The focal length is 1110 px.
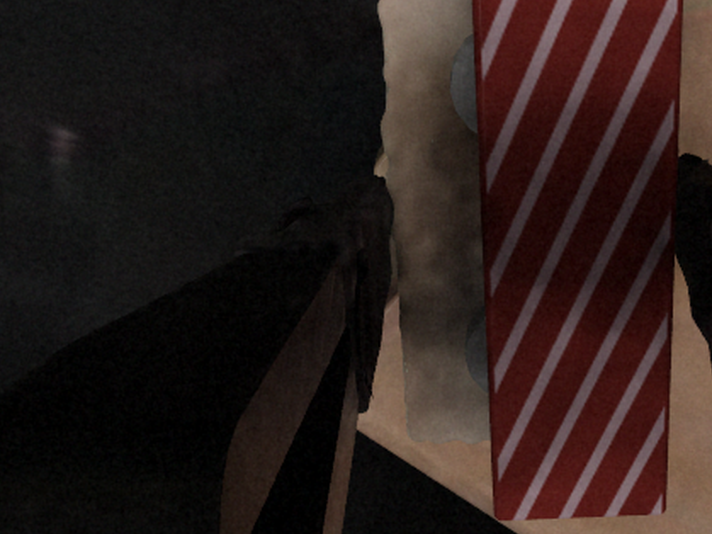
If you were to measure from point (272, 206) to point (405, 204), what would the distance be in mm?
174

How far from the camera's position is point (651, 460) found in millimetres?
136

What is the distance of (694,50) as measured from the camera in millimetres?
167

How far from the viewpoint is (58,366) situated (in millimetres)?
92

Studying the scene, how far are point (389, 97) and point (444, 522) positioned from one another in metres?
0.247

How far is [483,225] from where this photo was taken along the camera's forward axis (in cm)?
12.4

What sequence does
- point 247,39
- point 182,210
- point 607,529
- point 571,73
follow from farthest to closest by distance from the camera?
point 182,210 → point 247,39 → point 607,529 → point 571,73

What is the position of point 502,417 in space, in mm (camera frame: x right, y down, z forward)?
(18, 18, 135)

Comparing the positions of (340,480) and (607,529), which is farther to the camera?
(607,529)

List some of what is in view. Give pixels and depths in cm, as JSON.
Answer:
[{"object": "striped box", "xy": [580, 36], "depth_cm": 11.3}]

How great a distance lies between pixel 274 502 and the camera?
0.386ft

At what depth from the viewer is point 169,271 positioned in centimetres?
32.1

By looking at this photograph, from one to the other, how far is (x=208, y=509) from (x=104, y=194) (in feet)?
0.804

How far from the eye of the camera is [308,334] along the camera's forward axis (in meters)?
0.104

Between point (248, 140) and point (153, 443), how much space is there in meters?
0.226

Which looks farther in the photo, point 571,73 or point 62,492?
point 571,73

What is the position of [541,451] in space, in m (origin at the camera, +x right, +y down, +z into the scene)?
(0.023, 0.023, 0.136)

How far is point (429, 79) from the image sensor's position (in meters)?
0.129
